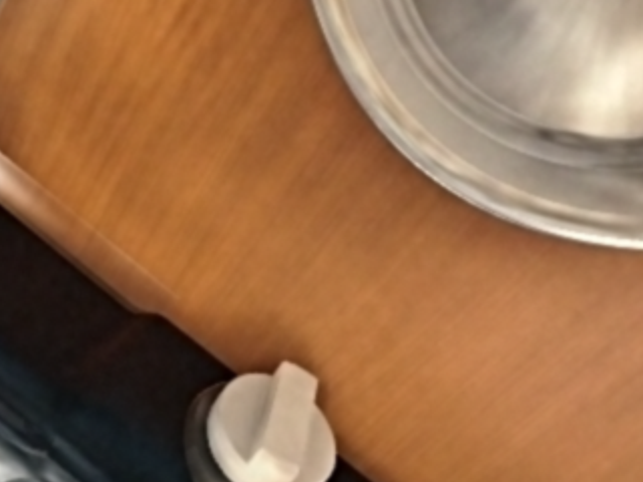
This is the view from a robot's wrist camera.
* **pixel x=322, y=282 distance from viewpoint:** 14.9 cm
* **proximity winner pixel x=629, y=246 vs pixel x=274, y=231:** pixel x=629, y=246
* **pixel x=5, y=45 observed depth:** 14.7 cm
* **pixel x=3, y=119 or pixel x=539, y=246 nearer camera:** pixel x=539, y=246
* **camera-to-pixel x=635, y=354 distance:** 13.8 cm
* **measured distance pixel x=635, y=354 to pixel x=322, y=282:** 6.4 cm
